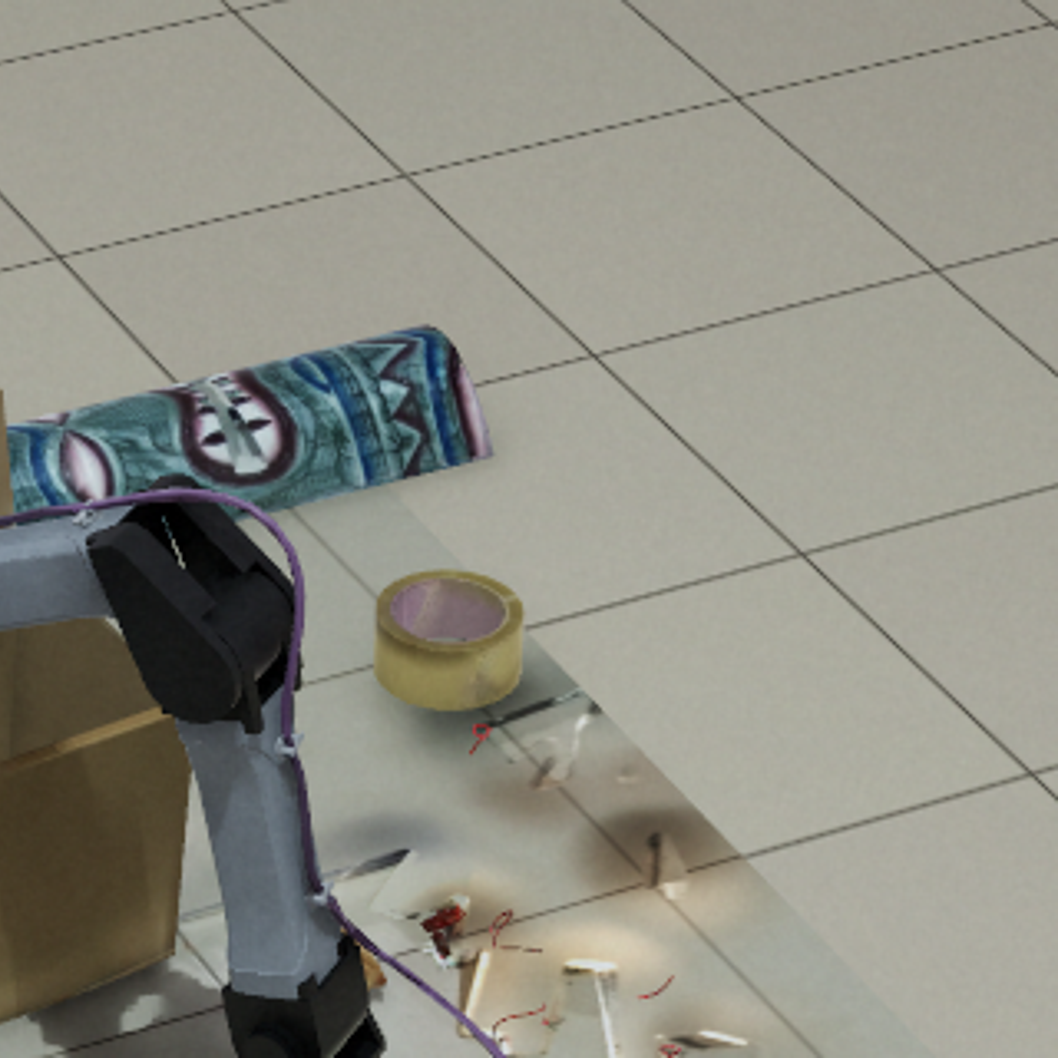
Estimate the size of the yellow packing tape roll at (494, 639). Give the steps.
Actual size: about 10.1 cm
Opposite edges: (374, 639), (521, 639)
Size in the image = 521 - 374 = 147 px
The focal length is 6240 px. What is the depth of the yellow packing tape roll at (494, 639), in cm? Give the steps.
Depth = focal length * actual size / size in the image = 6240 * 10.1 / 147 = 428.7 cm
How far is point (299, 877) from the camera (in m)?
3.727
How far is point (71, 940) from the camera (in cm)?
397.5
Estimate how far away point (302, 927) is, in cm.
373.8
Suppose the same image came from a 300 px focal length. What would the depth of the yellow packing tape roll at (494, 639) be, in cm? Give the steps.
Depth = focal length * actual size / size in the image = 300 * 10.1 / 147 = 20.6 cm
